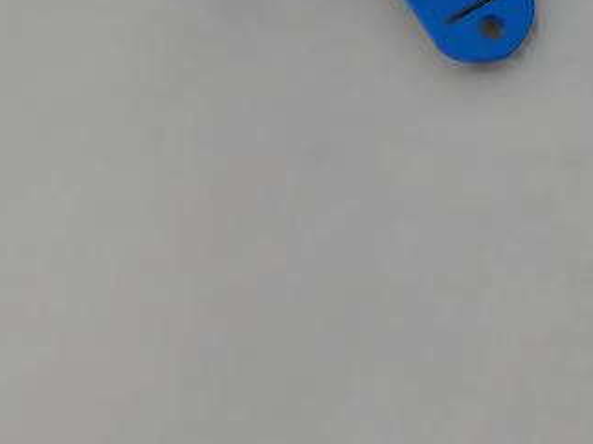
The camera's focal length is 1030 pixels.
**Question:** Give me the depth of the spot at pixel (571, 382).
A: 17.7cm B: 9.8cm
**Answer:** A

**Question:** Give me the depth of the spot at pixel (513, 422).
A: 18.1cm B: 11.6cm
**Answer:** A

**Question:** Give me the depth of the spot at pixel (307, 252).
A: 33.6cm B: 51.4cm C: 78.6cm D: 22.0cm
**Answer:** D

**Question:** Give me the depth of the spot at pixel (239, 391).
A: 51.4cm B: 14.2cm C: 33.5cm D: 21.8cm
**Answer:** D

